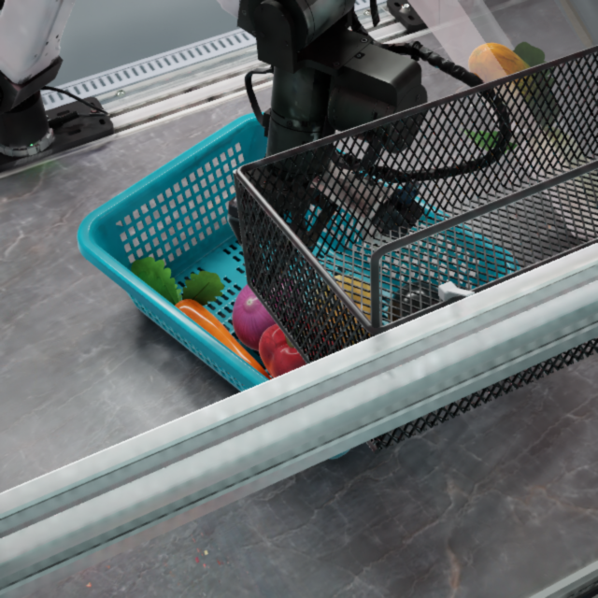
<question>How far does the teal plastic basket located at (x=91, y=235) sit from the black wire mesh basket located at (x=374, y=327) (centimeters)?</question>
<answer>56.1 cm</answer>
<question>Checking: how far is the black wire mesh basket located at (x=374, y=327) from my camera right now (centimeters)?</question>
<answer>45.4 cm</answer>
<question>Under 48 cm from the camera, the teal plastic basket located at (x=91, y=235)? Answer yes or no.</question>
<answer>no</answer>
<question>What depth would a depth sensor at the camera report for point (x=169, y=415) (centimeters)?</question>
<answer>95.4 cm</answer>
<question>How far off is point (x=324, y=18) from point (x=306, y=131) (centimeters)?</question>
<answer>10.1 cm</answer>
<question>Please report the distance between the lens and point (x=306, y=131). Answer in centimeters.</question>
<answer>84.7 cm</answer>
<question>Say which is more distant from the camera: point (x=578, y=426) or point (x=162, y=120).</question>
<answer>point (x=162, y=120)</answer>
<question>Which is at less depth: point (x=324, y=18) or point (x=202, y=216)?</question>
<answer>point (x=324, y=18)</answer>
